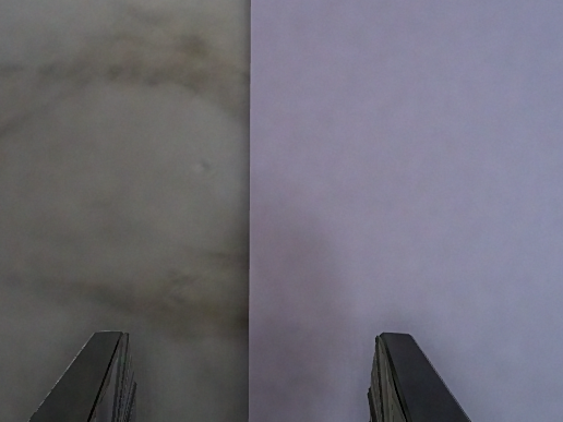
### In image terms, is the spot at column 531, row 93 left of the end effector? Write 1 for yes and 0 for no.
0

### how much further does the gripper need to advance to be level with the spot at column 531, row 93
In m, please. No need to be exact.
0.04 m

